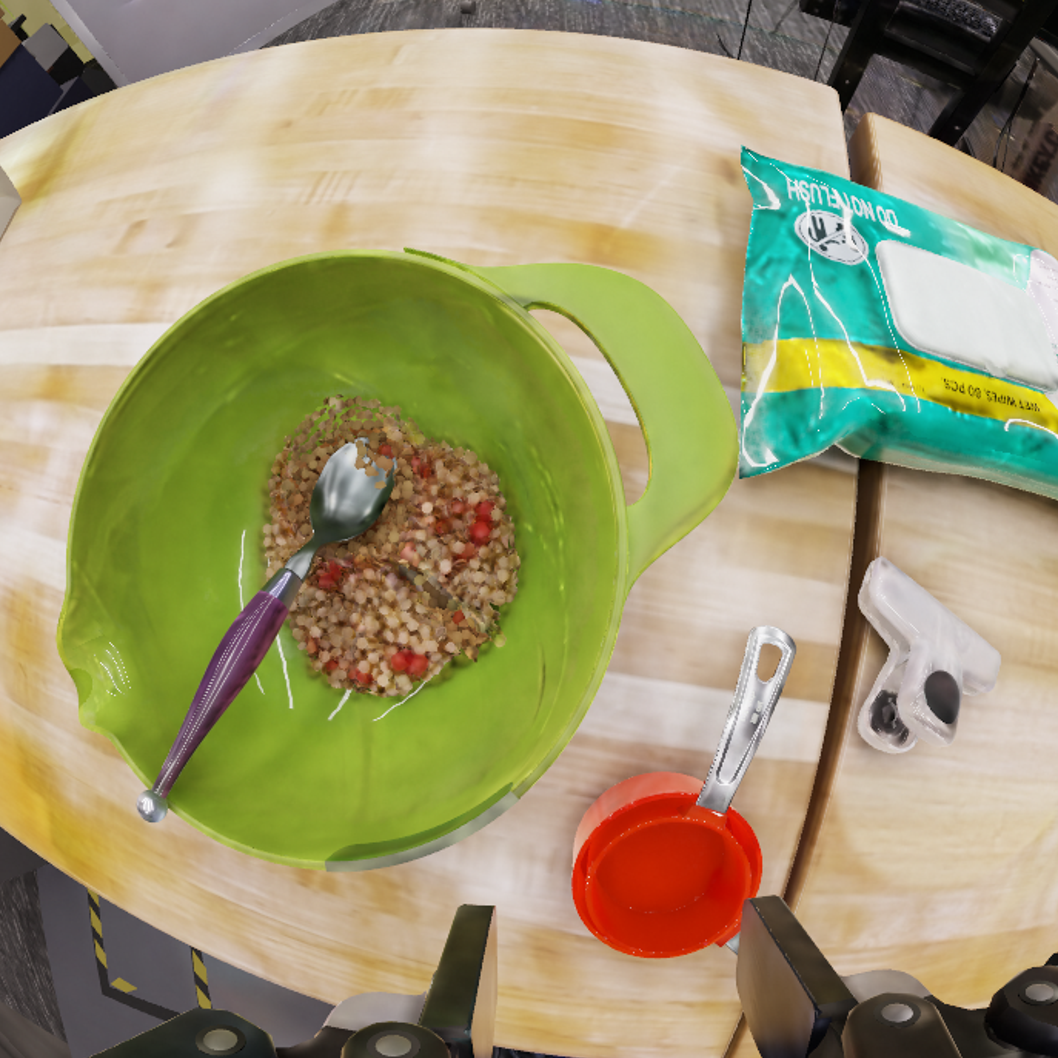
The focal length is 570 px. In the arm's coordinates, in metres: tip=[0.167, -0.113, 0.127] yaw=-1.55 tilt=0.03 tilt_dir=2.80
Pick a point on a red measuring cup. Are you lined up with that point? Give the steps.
Red measuring cup: at (658, 907)
Going straight down, the gripper lands at: (595, 765)
Offset right in the image ≈ 0.028 m
Offset up in the image ≈ -0.066 m
Image right, in the arm's axes = (cos(yaw), sin(yaw)) = (cos(-1.55), sin(-1.55)) = (0.021, -1.000)
Image up, in the arm's axes = (-sin(yaw), cos(yaw)) = (1.000, 0.021)
Move = offset right × image right + offset up × image up = 0.028 × (0.021, -1.000) + (-0.066) × (1.000, 0.021) = (-0.065, -0.029) m
Target = tip + move = (0.167, -0.113) + (-0.065, -0.029) = (0.102, -0.142) m
Length of the move = √((-0.065)² + (-0.029)²) = 0.071 m
Lined up (within 0.02 m)? 0.071 ≥ 0.02, so no
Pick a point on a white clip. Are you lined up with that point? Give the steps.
White clip: at (932, 639)
Going straight down, the gripper lands at: (595, 765)
Offset right in the image ≈ 0.142 m
Offset up in the image ≈ 0.048 m
Image right, in the arm's axes = (cos(yaw), sin(yaw)) = (cos(-1.55), sin(-1.55)) = (0.021, -1.000)
Image up, in the arm's axes = (-sin(yaw), cos(yaw)) = (1.000, 0.021)
Move = offset right × image right + offset up × image up = 0.142 × (0.021, -1.000) + 0.048 × (1.000, 0.021) = (0.051, -0.141) m
Target = tip + move = (0.167, -0.113) + (0.051, -0.141) = (0.218, -0.254) m
Length of the move = √(0.051² + (-0.141)²) = 0.150 m
Lined up (within 0.02 m)? 0.150 ≥ 0.02, so no
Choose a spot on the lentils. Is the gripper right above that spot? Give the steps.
Lentils: at (441, 527)
Going straight down, the gripper lands at: (595, 765)
Offset right in the image ≈ -0.060 m
Offset up in the image ≈ 0.096 m
Image right, in the arm's axes = (cos(yaw), sin(yaw)) = (cos(-1.55), sin(-1.55)) = (0.021, -1.000)
Image up, in the arm's axes = (-sin(yaw), cos(yaw)) = (1.000, 0.021)
Move = offset right × image right + offset up × image up = -0.060 × (0.021, -1.000) + 0.096 × (1.000, 0.021) = (0.095, 0.062) m
Target = tip + move = (0.167, -0.113) + (0.095, 0.062) = (0.262, -0.051) m
Length of the move = √(0.095² + 0.062²) = 0.113 m
Lined up (within 0.02 m)? 0.113 ≥ 0.02, so no
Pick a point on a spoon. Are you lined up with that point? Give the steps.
Spoon: at (338, 495)
Going straight down, the gripper lands at: (595, 765)
Offset right in the image ≈ -0.105 m
Offset up in the image ≈ 0.110 m
Image right, in the arm's axes = (cos(yaw), sin(yaw)) = (cos(-1.55), sin(-1.55)) = (0.021, -1.000)
Image up, in the arm's axes = (-sin(yaw), cos(yaw)) = (1.000, 0.021)
Move = offset right × image right + offset up × image up = -0.105 × (0.021, -1.000) + 0.110 × (1.000, 0.021) = (0.108, 0.107) m
Target = tip + move = (0.167, -0.113) + (0.108, 0.107) = (0.275, -0.006) m
Length of the move = √(0.108² + 0.107²) = 0.152 m
Lined up (within 0.02 m)? 0.152 ≥ 0.02, so no
